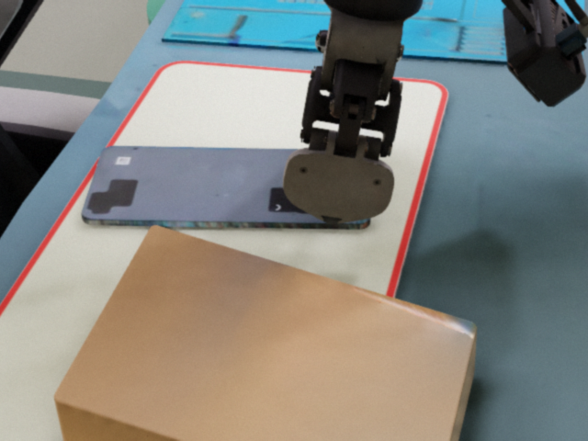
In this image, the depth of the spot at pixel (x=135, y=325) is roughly 57 centimeters.
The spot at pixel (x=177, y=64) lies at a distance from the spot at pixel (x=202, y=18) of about 7 centimeters.
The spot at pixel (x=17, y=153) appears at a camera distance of 142 centimeters.
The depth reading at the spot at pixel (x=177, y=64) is 83 centimeters.
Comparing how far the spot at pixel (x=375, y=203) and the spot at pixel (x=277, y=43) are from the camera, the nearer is the spot at pixel (x=375, y=203).
